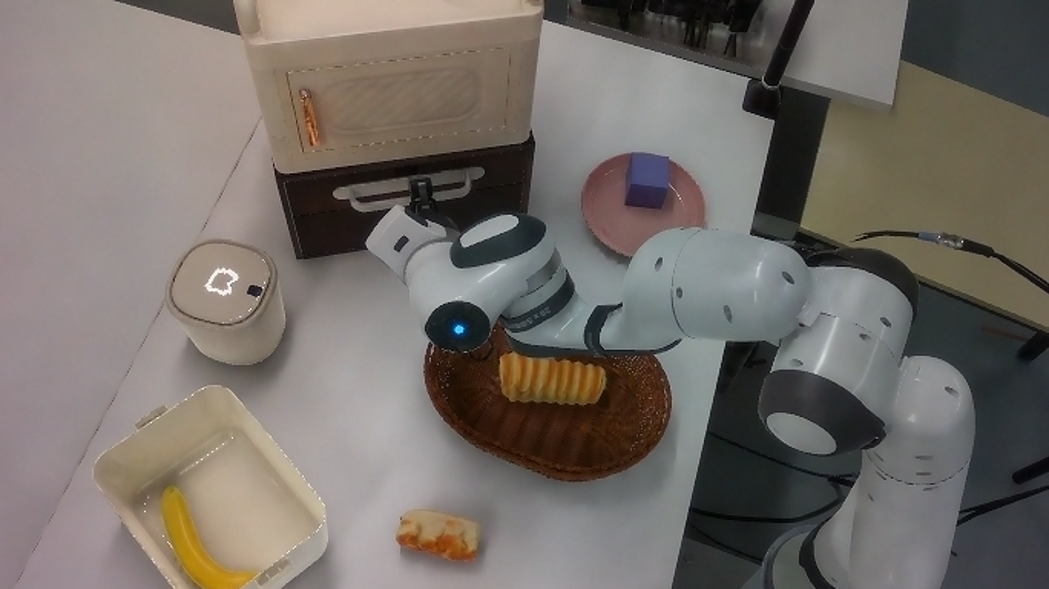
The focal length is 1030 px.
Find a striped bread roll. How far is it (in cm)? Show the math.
Pixel: (548, 388)
Edges: (500, 375), (605, 382)
Size in the image = √((605 − 500)² + (382 − 375)²) = 105 px
Real size ≈ 14.9 cm
Depth = focal length × real size ÷ size in the image = 1030 × 14.9 ÷ 105 = 146.2 cm
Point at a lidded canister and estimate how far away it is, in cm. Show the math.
Pixel: (223, 309)
Edges: (167, 280), (285, 320)
Size in the image = √((285 − 167)² + (320 − 280)²) = 125 px
Real size ≈ 16.7 cm
Depth = focal length × real size ÷ size in the image = 1030 × 16.7 ÷ 125 = 137.6 cm
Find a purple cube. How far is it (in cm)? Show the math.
Pixel: (649, 174)
Edges: (644, 207), (650, 155)
Size in the image = √((650 − 644)² + (207 − 155)²) = 52 px
Real size ≈ 8.2 cm
Depth = focal length × real size ÷ size in the image = 1030 × 8.2 ÷ 52 = 162.4 cm
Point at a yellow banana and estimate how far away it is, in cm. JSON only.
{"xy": [210, 574], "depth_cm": 128.7}
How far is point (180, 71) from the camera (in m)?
1.667
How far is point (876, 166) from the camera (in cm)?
182.5
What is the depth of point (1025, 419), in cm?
243.1
